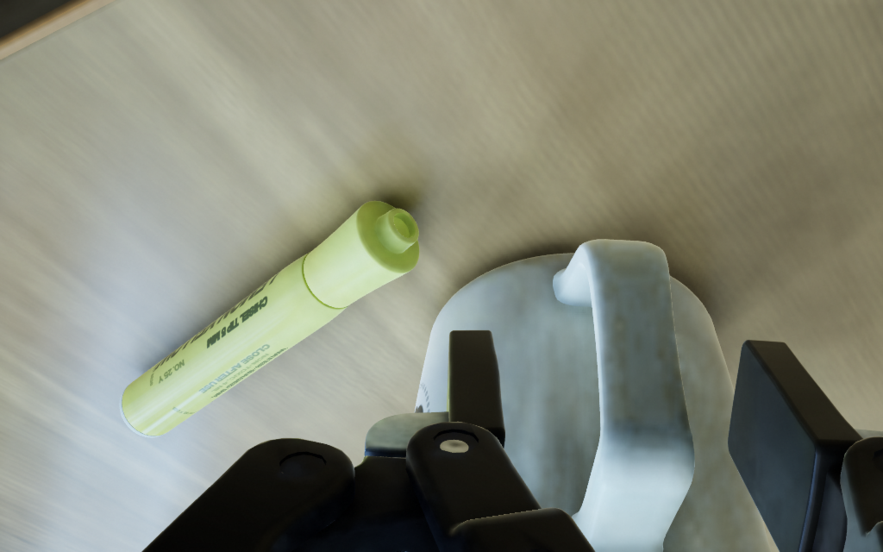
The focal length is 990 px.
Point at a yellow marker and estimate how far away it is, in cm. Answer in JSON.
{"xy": [292, 305], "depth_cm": 23.8}
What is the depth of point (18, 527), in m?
0.40
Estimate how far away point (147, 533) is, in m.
0.40
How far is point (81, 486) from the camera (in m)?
0.36
